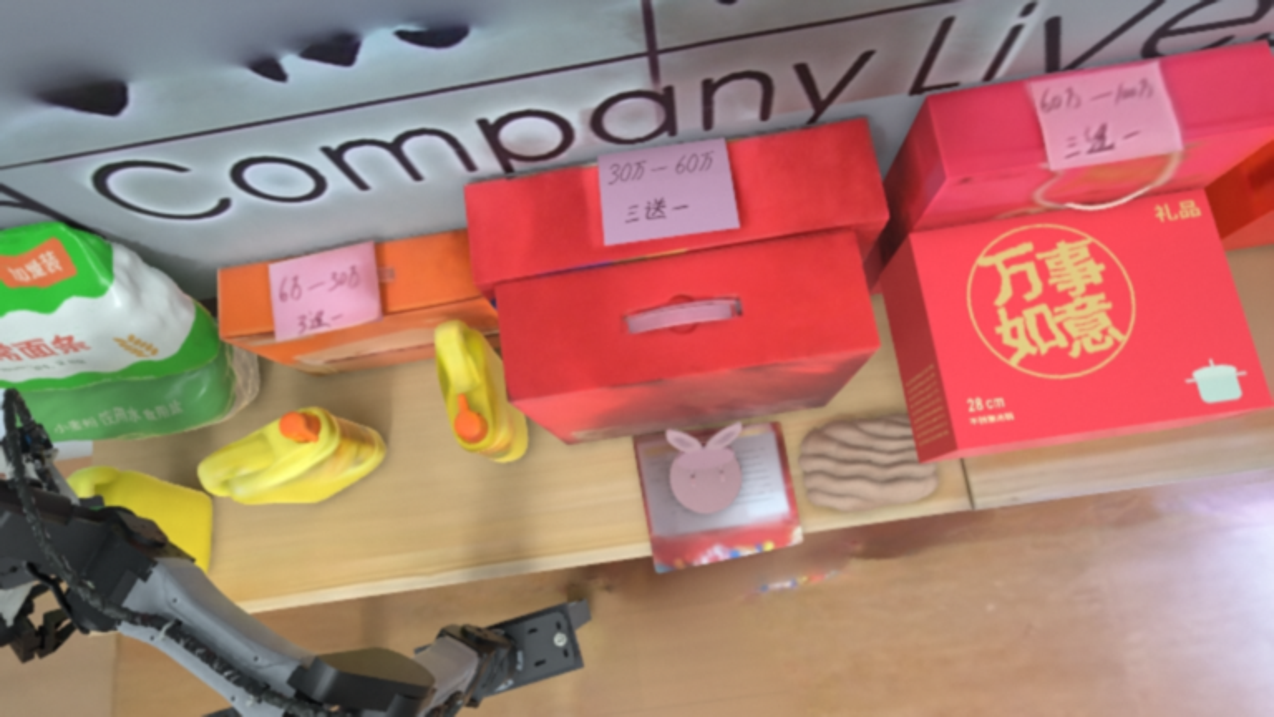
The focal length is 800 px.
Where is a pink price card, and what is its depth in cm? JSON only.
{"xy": [344, 294], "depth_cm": 90.6}
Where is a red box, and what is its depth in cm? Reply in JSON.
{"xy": [709, 329], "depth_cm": 76.5}
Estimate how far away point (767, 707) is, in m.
1.659
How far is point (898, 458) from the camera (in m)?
1.038
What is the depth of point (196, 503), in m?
1.089
